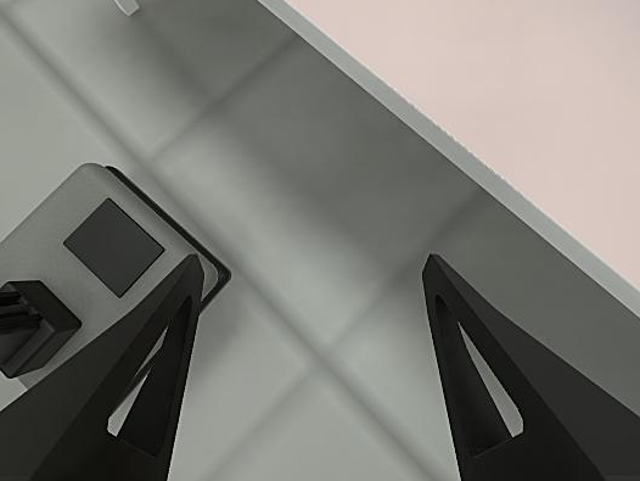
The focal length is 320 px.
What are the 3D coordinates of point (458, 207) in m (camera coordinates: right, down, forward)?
(0.425, -0.112, 0.994)

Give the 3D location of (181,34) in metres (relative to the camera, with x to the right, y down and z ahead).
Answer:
(-0.476, -0.715, 1.015)

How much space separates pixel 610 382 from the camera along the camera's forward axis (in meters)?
0.964

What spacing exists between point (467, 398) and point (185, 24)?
4.318ft

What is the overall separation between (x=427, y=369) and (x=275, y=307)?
0.463 metres

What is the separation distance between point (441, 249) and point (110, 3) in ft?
4.576

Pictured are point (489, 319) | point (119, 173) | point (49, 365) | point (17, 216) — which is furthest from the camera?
point (17, 216)

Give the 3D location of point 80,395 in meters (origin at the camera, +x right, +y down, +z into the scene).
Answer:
(-0.050, 0.032, 0.069)

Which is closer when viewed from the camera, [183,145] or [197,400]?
[197,400]

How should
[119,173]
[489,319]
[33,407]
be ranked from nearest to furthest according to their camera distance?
[33,407]
[489,319]
[119,173]

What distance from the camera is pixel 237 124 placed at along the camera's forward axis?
0.993 m

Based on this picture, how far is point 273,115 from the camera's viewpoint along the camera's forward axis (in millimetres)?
1000

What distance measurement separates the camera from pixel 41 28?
999mm

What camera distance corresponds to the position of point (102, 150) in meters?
0.970

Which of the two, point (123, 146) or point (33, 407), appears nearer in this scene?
point (33, 407)

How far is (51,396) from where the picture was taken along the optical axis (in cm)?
6.9

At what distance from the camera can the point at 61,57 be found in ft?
3.257

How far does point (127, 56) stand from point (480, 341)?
1.320m

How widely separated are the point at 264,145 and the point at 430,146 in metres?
0.531

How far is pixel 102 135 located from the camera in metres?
0.974

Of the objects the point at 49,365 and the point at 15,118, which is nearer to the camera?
the point at 49,365

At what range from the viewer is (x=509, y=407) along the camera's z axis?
948mm

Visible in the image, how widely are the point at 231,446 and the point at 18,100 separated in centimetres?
126.1
